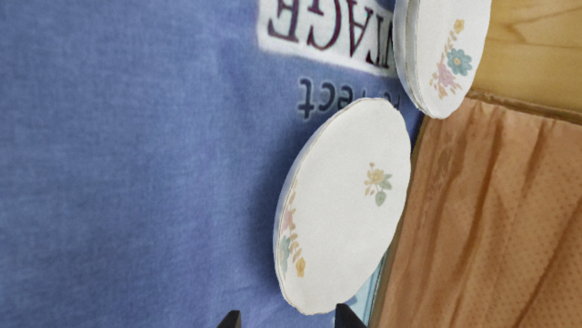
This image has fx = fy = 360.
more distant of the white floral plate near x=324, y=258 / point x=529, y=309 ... Point x=529, y=309
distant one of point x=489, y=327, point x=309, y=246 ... Point x=489, y=327
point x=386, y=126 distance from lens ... 20.0 cm
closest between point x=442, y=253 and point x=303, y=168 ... Point x=303, y=168
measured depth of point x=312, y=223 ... 18.9 cm
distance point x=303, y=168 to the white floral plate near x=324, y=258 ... 6.3 cm
